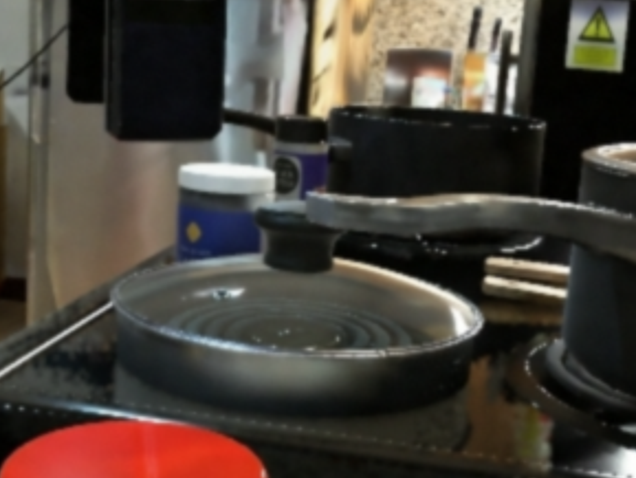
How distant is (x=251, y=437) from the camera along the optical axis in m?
0.476

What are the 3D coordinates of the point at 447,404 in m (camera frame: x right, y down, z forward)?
(0.065, 0.083, 0.551)

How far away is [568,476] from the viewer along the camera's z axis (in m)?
0.457

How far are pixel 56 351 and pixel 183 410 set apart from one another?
110mm

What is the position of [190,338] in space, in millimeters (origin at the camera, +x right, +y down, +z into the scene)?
(-61, 47, 519)

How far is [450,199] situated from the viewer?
458 millimetres

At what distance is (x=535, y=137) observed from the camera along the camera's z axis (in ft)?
3.219

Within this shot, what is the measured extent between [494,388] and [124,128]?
41.6 centimetres

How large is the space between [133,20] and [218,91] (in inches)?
0.80

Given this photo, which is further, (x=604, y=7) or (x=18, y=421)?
(x=604, y=7)

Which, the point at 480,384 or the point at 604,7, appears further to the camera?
the point at 604,7

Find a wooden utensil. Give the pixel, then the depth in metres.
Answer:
[513, 294], 0.759 metres

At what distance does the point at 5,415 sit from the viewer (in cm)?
49.4

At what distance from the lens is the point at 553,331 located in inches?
27.59

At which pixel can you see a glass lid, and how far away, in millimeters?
[381,333], 533 millimeters

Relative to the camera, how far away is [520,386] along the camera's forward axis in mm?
580

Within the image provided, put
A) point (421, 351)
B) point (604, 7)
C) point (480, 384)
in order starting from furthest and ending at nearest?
point (604, 7) > point (480, 384) > point (421, 351)

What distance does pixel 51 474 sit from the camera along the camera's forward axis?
0.717 ft

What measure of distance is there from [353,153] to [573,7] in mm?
367
